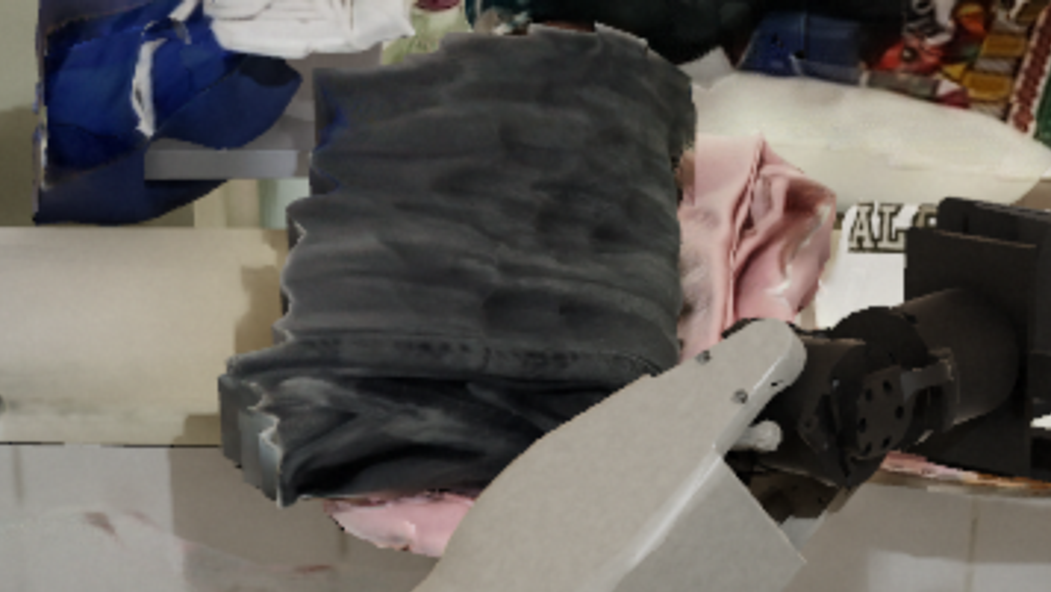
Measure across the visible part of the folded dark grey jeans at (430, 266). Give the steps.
True size: about 20.0 cm
Edge pixels: (282, 266), (680, 266)
Apparent size = 680 - 282 = 398 px
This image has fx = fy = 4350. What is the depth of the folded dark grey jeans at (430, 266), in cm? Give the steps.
Distance = focal length * true size / apparent size = 4350 * 20.0 / 398 = 218.6 cm
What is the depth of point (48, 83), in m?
2.28
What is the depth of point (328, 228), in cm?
218.9
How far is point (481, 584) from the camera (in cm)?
179.4
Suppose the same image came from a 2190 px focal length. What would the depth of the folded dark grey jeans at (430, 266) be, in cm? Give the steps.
Distance = focal length * true size / apparent size = 2190 * 20.0 / 398 = 110.1 cm
